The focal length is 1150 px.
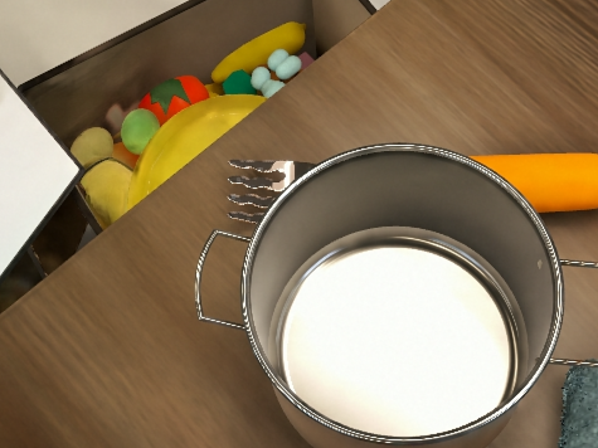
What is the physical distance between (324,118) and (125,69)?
0.588 m

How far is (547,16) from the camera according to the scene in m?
0.449

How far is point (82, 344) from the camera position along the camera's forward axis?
0.407m

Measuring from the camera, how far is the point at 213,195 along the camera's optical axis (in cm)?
42.7

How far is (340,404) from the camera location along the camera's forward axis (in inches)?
15.44

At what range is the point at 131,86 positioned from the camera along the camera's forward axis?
3.347 feet

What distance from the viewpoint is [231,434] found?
39.1cm

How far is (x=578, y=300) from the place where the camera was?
0.403m

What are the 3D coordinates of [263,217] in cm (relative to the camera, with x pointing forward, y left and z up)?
(35.0, 1.1, 0.2)

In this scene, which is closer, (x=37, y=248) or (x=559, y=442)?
(x=559, y=442)

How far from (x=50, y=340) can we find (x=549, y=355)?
0.589 feet

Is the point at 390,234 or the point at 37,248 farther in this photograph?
the point at 37,248

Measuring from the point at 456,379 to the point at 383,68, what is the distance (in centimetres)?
12.6

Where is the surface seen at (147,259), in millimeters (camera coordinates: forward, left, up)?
(418, 55, -13)

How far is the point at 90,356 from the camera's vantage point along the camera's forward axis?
1.329 ft

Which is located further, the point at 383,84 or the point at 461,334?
the point at 383,84

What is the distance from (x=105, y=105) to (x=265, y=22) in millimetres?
163
